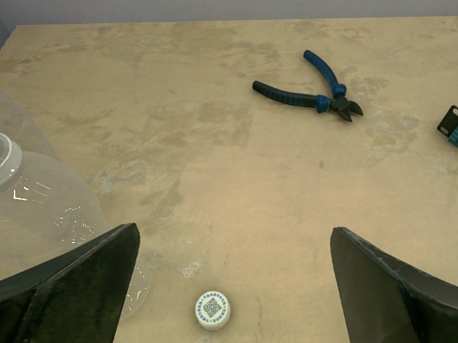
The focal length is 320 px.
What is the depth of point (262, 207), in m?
0.349
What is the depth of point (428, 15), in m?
0.591
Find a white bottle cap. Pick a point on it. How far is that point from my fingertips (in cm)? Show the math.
Where the fingertips would meet: at (232, 221), depth ~ 14.1 cm
White bottle cap: at (208, 310), depth ~ 27.3 cm
Ahead = object depth - fingertip depth = 27.3 - 14.1 = 13.2 cm
Right of the fingertips ~ -3.1 cm
Down from the fingertips ~ 9.3 cm
Straight-line distance = sqrt(ahead**2 + right**2 + down**2) = sqrt(13.2**2 + (-3.1)**2 + 9.3**2) = 16.4 cm
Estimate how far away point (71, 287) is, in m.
0.095
